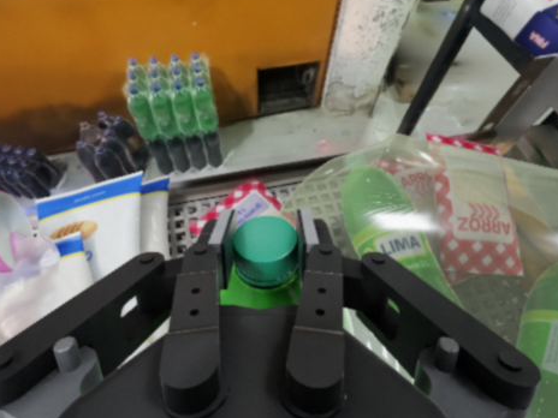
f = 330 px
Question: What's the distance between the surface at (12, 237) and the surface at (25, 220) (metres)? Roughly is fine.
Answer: 0.04 m

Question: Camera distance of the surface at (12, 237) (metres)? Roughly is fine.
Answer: 0.34 m

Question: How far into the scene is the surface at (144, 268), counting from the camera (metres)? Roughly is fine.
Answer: 0.12 m

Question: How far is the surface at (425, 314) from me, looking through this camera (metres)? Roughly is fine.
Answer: 0.10 m

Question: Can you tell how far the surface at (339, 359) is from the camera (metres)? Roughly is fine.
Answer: 0.07 m

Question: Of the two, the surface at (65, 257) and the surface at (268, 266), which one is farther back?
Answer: the surface at (65, 257)

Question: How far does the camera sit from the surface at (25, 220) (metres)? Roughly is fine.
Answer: 0.37 m

